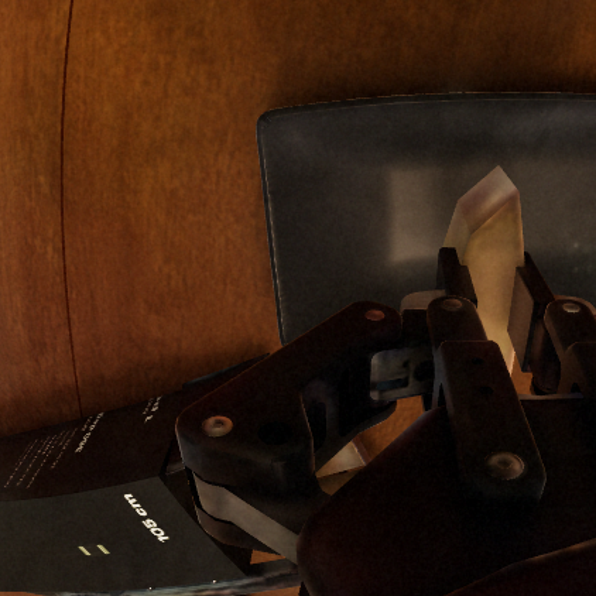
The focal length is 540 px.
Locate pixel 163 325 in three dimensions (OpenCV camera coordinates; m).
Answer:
(-0.068, 0.014, 0.267)

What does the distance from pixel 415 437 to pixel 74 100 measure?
21.1 cm

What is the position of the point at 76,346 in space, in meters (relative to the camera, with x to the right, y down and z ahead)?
(-0.121, 0.028, 0.280)

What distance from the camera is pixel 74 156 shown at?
0.231 metres

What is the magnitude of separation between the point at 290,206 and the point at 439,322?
10.2 cm

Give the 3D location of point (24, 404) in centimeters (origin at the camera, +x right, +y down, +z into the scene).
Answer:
(-17.2, 6.8, 30.8)

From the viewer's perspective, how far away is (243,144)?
221 millimetres

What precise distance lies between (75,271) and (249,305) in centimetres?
9.1

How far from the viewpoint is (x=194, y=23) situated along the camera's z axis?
7.85 inches

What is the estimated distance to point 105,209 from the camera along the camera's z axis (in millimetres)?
242

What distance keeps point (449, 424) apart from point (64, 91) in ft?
0.712

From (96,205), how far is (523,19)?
0.671ft

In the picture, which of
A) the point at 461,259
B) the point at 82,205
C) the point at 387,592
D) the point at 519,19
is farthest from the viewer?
the point at 82,205

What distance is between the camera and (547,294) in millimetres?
130

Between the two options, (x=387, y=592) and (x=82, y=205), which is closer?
(x=387, y=592)

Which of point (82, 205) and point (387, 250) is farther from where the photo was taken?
point (82, 205)

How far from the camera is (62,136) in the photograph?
0.746ft

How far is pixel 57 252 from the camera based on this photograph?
25.5 centimetres

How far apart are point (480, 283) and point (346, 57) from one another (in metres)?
0.110

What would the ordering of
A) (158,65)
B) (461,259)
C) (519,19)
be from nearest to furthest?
1. (461,259)
2. (519,19)
3. (158,65)

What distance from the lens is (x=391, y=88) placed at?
20.3cm

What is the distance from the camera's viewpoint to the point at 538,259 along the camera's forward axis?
219 mm

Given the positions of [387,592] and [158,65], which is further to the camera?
[158,65]
